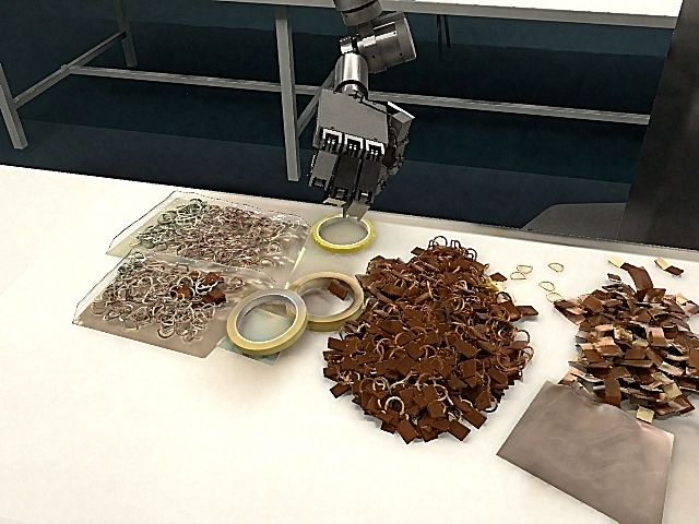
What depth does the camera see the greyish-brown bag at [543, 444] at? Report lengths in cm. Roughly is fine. 66 centimeters.
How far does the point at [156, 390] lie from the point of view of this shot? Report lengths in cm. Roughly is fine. 75 centimeters.
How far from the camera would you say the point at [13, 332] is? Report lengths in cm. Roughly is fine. 83 centimeters.
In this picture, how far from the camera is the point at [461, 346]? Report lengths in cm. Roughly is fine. 74 centimeters.
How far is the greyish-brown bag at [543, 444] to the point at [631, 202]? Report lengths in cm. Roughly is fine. 87 centimeters.
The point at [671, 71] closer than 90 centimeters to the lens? No.
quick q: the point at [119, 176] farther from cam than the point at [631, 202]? Yes.
